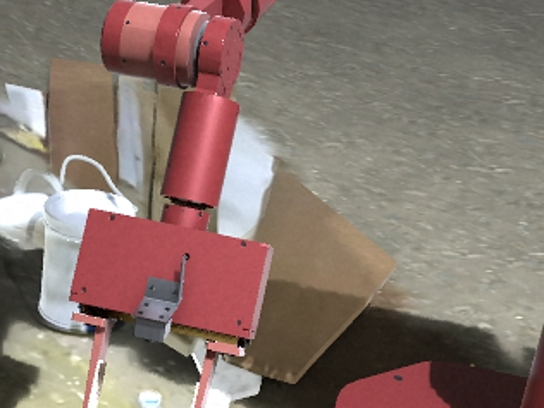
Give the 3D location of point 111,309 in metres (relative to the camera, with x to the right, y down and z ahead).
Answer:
(-0.122, 0.080, 0.998)

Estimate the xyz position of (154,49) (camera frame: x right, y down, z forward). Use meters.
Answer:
(-0.091, -0.120, 1.015)

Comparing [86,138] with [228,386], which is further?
[86,138]

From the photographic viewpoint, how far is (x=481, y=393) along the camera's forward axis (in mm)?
1769

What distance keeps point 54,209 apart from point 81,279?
48.22 inches

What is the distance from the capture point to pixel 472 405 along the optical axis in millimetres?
1738

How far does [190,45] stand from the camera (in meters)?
1.01

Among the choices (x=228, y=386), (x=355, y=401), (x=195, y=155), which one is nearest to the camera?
(x=195, y=155)

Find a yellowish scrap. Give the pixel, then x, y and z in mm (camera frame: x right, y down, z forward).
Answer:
[30,140], at (-536, -141, 2923)

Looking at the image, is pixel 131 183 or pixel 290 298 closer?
pixel 290 298

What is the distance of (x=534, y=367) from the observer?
1.49 m

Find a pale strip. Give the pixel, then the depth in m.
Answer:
(133,169), 2.853 m

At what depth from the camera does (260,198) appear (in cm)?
279.2

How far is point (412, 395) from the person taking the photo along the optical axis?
1740 millimetres

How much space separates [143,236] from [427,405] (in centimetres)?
81.8

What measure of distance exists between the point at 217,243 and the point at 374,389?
793 mm

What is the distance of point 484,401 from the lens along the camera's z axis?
1750 millimetres

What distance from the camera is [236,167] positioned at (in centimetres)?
292.9

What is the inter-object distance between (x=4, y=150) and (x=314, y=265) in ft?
2.46
